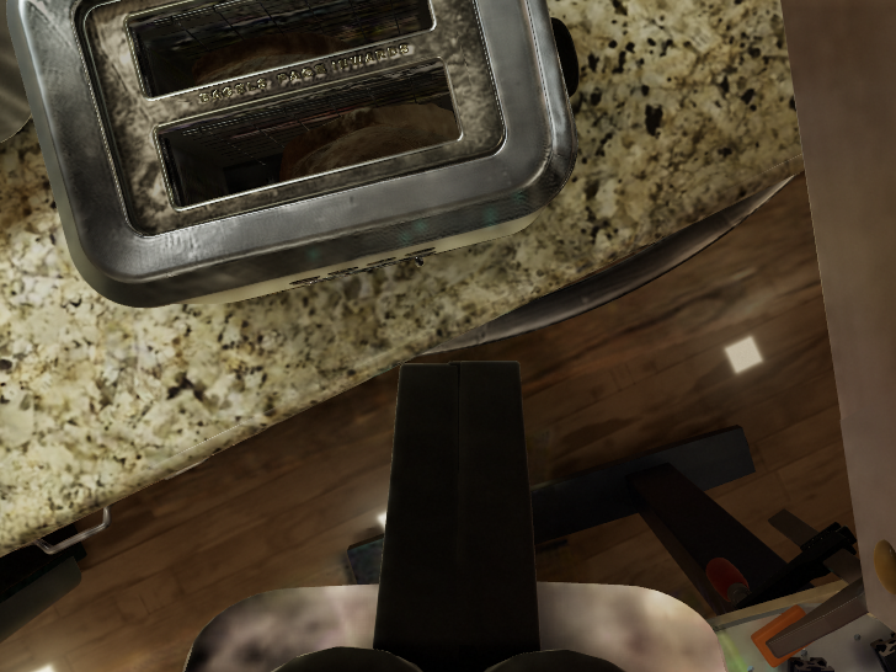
I need to center on the spot at (373, 46). Shift left or right? Reply in plain English.
To bring the tool in line with the spot at (373, 46), nudge it left.
If the gripper were to line up with the spot at (561, 138), would it shift left or right? Reply in plain English.
With respect to the fingers, the spot at (561, 138) is located on the right.
Measure the gap from the fingertips to the spot at (831, 206). Give it in mm. Reply in plain English.
The spot at (831, 206) is located 103 millimetres from the end effector's fingertips.
How far is the spot at (373, 46) in front of your fingers, counting only the gripper's forward direction in mm? Reply in plain English.
The axial distance from the jaws to the spot at (373, 46) is 414 millimetres.
